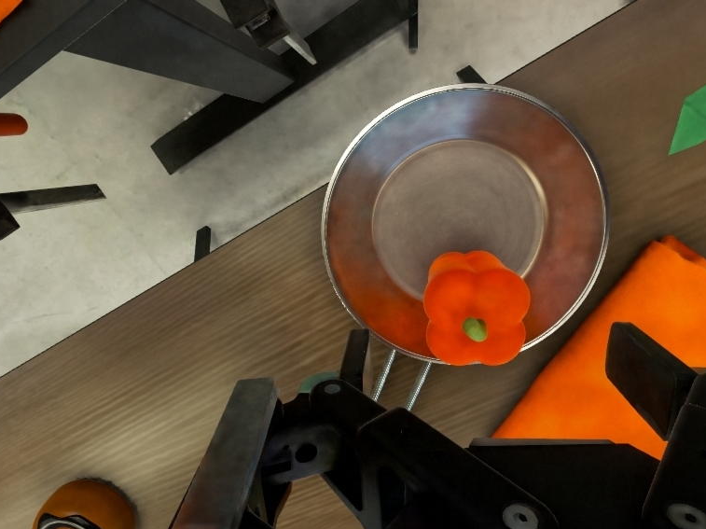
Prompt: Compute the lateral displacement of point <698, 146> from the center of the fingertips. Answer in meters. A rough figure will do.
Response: right 0.11 meters

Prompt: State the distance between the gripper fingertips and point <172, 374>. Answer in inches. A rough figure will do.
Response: approximately 8 inches

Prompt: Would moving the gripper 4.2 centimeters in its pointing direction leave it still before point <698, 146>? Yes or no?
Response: yes

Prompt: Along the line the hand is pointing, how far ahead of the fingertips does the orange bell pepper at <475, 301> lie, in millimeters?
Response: approximately 9 millimeters

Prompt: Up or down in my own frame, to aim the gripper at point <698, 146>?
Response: up

